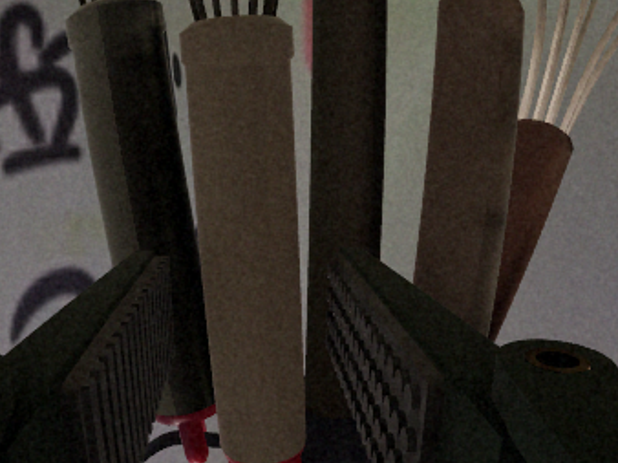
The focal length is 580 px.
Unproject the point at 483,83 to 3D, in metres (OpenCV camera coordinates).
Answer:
(0.037, -0.032, 0.116)

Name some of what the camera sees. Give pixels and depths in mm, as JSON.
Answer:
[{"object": "white wire whisk", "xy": [536, 172], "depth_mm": 152}, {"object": "dark grey handled whisk", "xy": [138, 134], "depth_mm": 125}, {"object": "beige handled whisk", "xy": [269, 399], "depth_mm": 120}]

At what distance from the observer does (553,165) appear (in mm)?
153

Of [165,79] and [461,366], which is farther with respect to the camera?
[165,79]

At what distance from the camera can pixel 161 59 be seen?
12.9 cm

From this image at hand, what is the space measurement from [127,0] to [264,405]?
0.094 meters

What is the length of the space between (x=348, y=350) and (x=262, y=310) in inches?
0.92

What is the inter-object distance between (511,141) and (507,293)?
50 mm

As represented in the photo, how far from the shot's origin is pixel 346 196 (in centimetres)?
13.7

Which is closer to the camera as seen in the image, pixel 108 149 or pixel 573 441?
pixel 573 441

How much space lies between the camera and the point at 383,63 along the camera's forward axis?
0.137 meters

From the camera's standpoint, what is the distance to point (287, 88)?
11.0 centimetres

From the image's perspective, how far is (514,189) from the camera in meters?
0.154

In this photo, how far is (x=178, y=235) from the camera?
0.133 m

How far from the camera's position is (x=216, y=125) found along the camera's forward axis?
0.348 ft

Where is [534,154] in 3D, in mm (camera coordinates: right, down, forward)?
(62, -22, 153)

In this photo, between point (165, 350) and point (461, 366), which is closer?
point (461, 366)

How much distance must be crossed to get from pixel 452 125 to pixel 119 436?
91 millimetres
